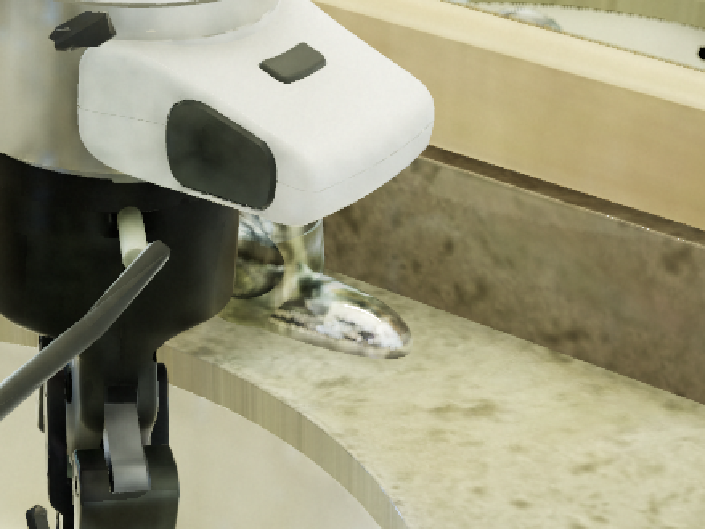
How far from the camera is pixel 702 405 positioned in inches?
32.72

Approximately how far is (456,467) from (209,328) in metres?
0.152

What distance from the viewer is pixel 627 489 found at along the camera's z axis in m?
0.773

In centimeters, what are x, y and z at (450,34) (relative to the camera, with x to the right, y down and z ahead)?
(4.3, -10.0, 84.2)

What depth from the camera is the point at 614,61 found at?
2.649 ft

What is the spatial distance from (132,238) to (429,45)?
38.3cm

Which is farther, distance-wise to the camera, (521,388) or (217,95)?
(521,388)

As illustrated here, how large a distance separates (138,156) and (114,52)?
0.091ft

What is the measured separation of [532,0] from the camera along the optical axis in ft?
2.716

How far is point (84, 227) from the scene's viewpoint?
20.10 inches

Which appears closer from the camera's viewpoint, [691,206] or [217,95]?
[217,95]

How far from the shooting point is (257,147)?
18.55 inches

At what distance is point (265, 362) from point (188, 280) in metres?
0.324

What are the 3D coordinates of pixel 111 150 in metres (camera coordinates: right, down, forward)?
(-0.061, -0.029, 0.490)

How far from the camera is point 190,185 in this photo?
48.5 cm

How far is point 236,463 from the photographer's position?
2.841 ft

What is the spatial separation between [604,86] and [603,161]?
0.034m

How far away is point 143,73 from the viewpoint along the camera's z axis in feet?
1.569

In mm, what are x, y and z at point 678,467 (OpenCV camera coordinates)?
(135, 84, 789)

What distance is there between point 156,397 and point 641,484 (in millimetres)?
299
